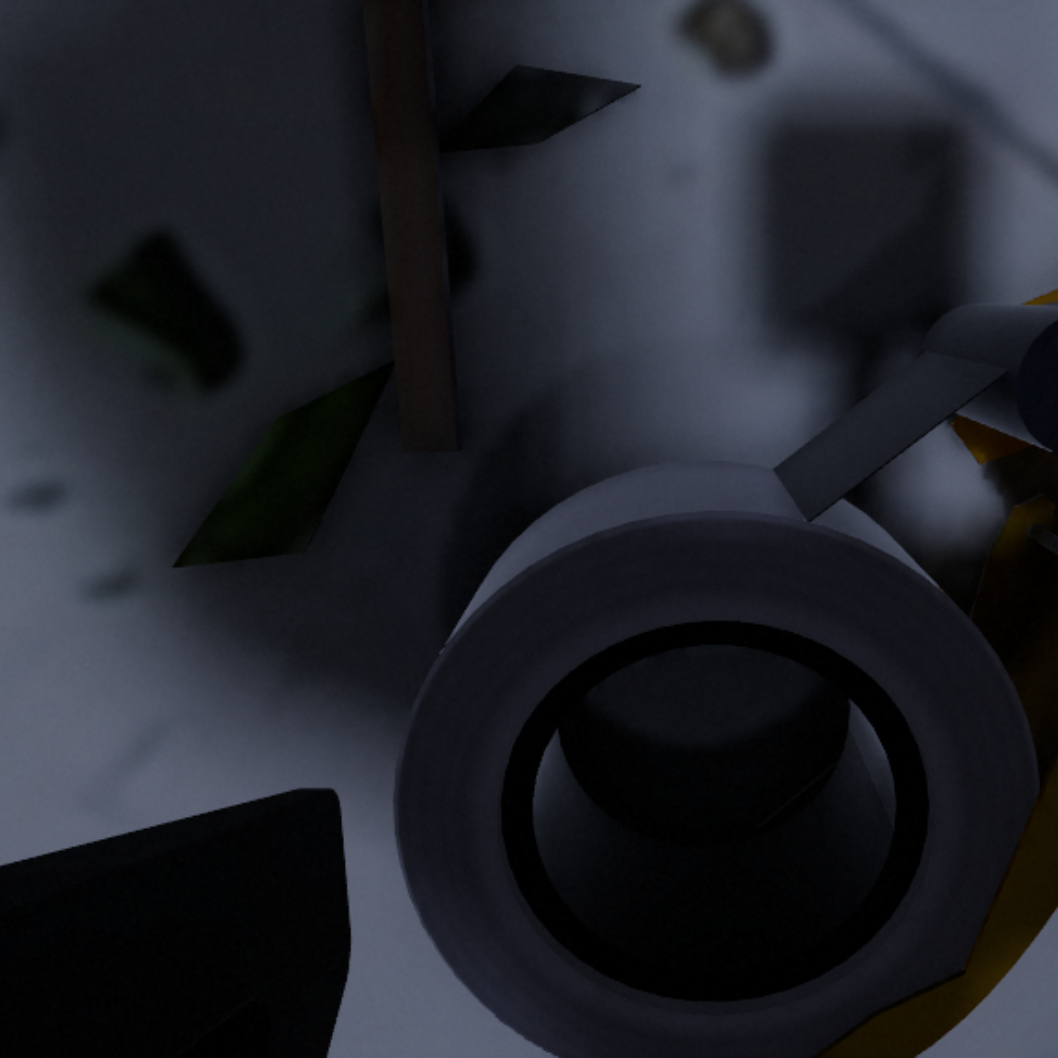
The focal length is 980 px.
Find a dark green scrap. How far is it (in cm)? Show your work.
Position in the image: (269, 504)
Edges: (257, 445), (332, 497)
Apparent span = √((332 − 257)² + (497 − 445)²) = 91 px
Actual span ≈ 1.8 cm
Depth = focal length × actual span / apparent span = 980 × 1.8 / 91 = 19.4 cm
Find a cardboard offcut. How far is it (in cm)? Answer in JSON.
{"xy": [438, 382], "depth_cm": 19.4}
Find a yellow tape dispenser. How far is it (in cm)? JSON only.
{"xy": [972, 827], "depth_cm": 16.4}
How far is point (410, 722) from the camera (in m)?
0.162
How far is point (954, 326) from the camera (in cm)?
18.3
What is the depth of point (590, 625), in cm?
15.7
